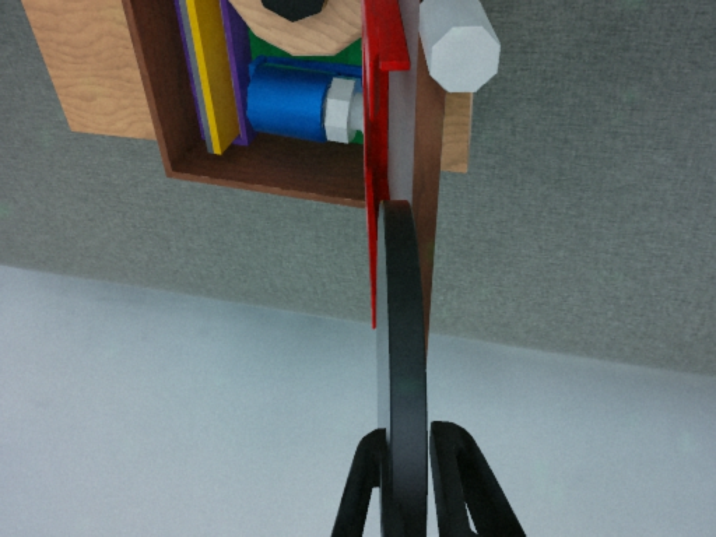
Aligning the claw with the yellow rectangular block in the tool frame takes 2.7 inches left and 0.8 inches up.
The gap from the gripper tips to the blue cylinder is around 8.1 inches.
Moving straight along its axis, the tool tip reaches the level of the yellow rectangular block after 8.2 inches.
